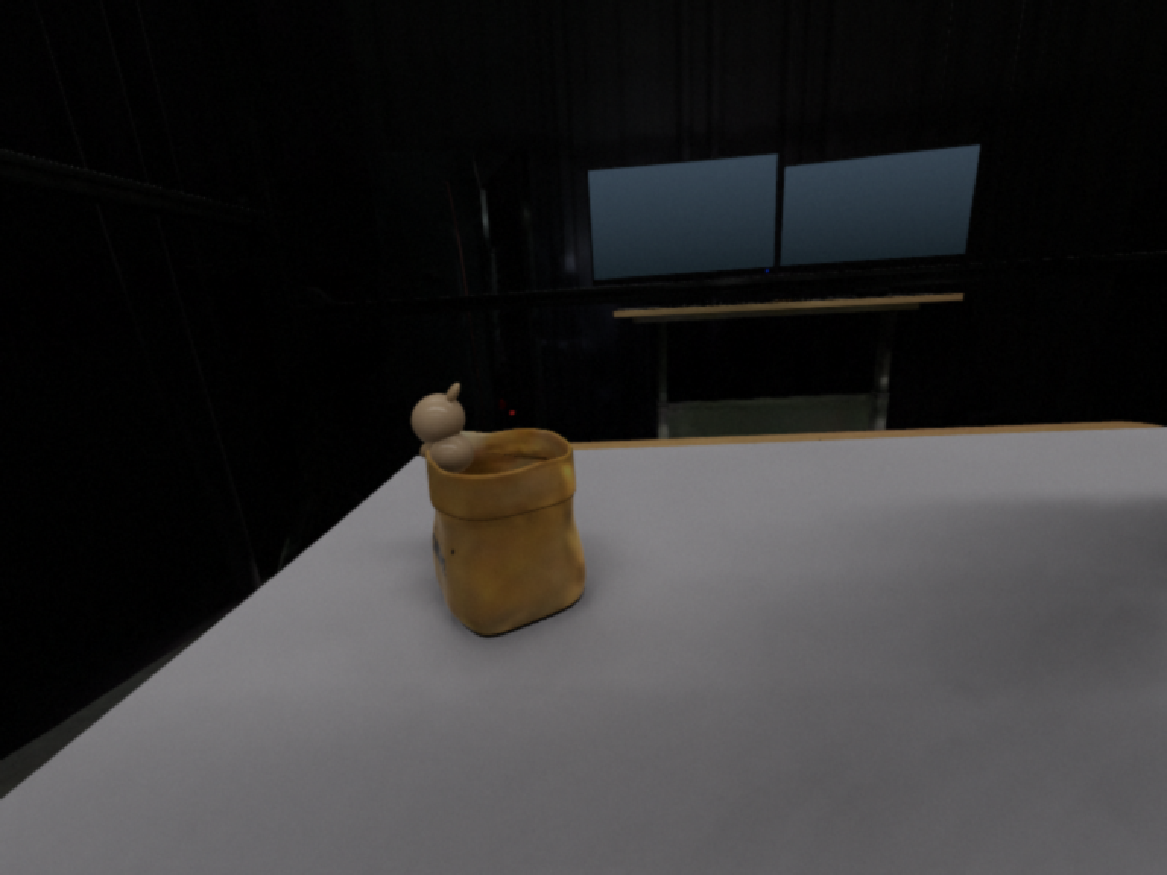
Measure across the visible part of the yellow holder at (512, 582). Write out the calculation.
Physical size ≈ 6.5 cm
Edge pixels: (434, 516), (574, 494)
Size in pixels = √((574 - 434)² + (516 - 494)²) = 142 px
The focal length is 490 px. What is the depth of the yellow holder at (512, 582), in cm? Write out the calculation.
Distance from the camera = focal length · physical size / size in pixels = 490 · 6.5 / 142 = 22.4 cm
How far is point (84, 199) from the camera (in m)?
0.77
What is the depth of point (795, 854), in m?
0.13
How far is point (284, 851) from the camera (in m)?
0.14
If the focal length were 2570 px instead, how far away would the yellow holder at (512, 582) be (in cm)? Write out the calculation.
Distance from the camera = focal length · physical size / size in pixels = 2570 · 6.5 / 142 = 117.6 cm
